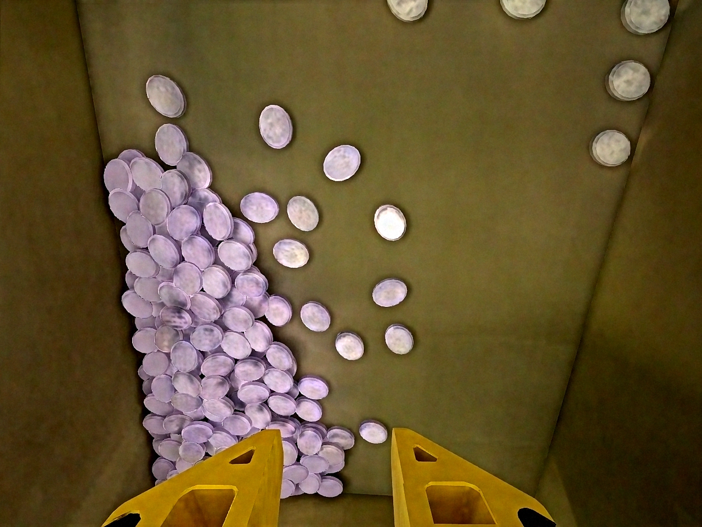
Give me the depth of pixel [368, 248]. (in inches) Reply in plain English.
Answer:
The scene depth at pixel [368, 248] is 4.8 inches.
camera to pixel [222, 476] distance pls
(in inches) Reply in plain English.
Answer:
The distance from the camera to pixel [222, 476] is 2.8 inches.
What's the spatial distance between pixel [368, 248] and pixel [222, 476] in inches? Reply in plain English.
Answer:
The distance from pixel [368, 248] to pixel [222, 476] is 3.0 inches.
Check whether the distance from the camera to the cream button near [600, 145] exceeds 3 inches. Return a boolean.
Answer:
True
